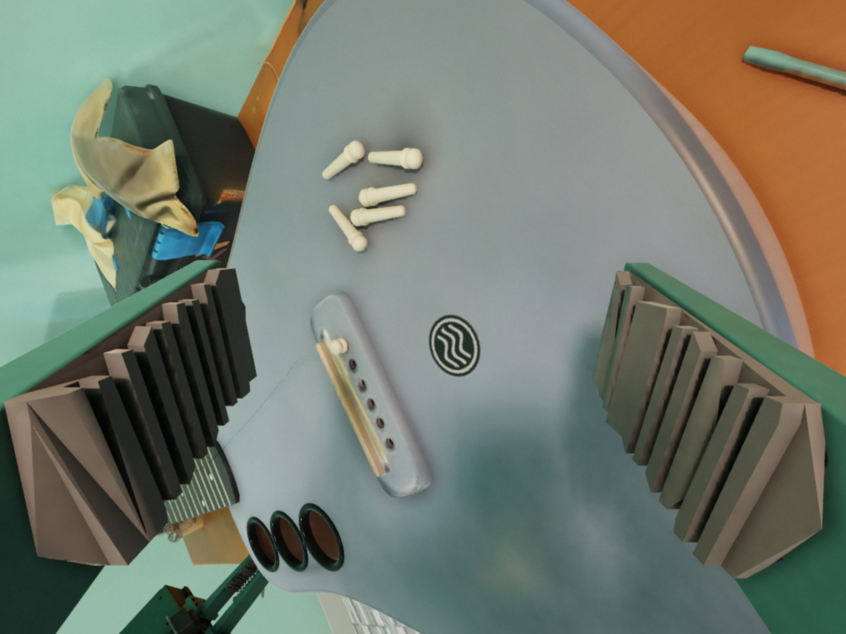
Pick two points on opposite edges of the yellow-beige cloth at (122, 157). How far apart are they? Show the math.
Physical span ≈ 13.4 cm
Opposite edges: (77, 111), (198, 234)
Span in pixels = sqrt((198 - 77)^2 + (234 - 111)^2) = 173 px
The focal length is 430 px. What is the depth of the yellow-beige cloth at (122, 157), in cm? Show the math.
Depth = focal length * physical span / span in pixels = 430 * 13.4 / 173 = 33.3 cm
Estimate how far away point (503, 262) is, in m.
0.15
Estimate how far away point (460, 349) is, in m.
0.18
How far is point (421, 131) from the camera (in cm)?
16.5
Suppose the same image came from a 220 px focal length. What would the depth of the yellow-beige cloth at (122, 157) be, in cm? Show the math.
Depth = focal length * physical span / span in pixels = 220 * 13.4 / 173 = 17.0 cm
